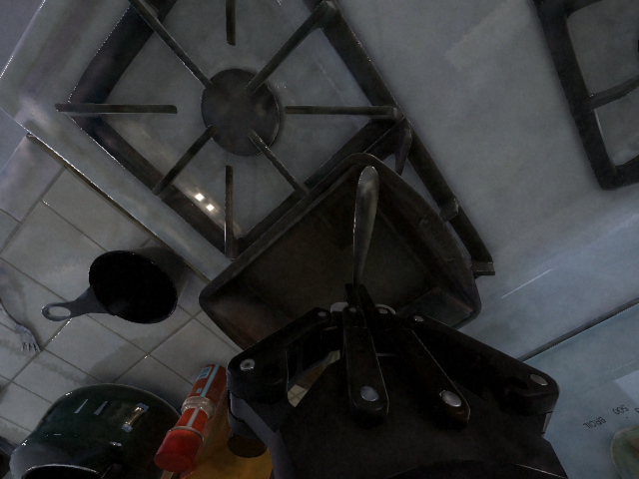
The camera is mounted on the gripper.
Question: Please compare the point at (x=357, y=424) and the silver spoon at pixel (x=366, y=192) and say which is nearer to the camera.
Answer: It's the point at (x=357, y=424).

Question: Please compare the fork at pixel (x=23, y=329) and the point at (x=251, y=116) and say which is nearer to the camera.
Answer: It's the point at (x=251, y=116).

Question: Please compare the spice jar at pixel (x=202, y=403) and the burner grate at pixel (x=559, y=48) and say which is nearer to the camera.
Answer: It's the burner grate.

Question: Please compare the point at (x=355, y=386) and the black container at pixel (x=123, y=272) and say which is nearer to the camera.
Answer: It's the point at (x=355, y=386).

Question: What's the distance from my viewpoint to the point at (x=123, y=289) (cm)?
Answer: Close to 26.3 cm.

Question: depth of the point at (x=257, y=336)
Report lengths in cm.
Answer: Estimated at 23.5 cm.

